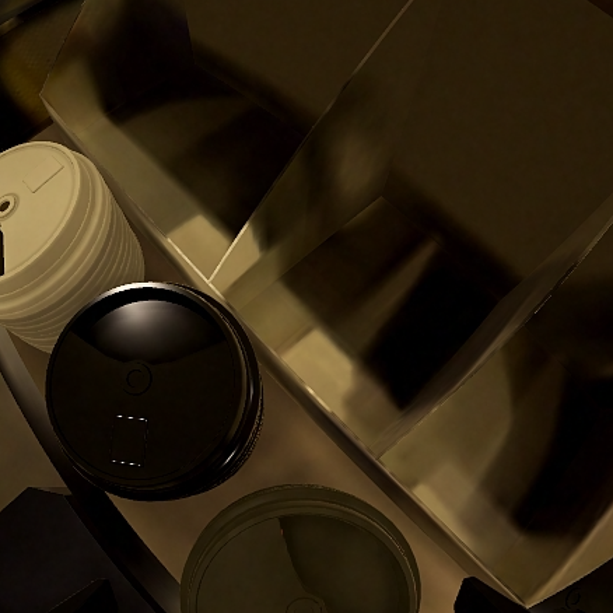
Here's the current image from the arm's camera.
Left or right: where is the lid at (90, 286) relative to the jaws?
Left.

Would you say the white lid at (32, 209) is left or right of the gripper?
Left.

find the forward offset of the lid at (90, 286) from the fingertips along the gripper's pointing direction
Roughly 10.4 centimetres.

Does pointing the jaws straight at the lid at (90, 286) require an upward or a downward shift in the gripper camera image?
Up.

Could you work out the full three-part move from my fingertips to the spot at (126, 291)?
6.5 centimetres left / 7.1 centimetres up / 8.8 centimetres forward.

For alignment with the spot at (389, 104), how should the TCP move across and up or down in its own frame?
4.8 centimetres right / 15.4 centimetres up.

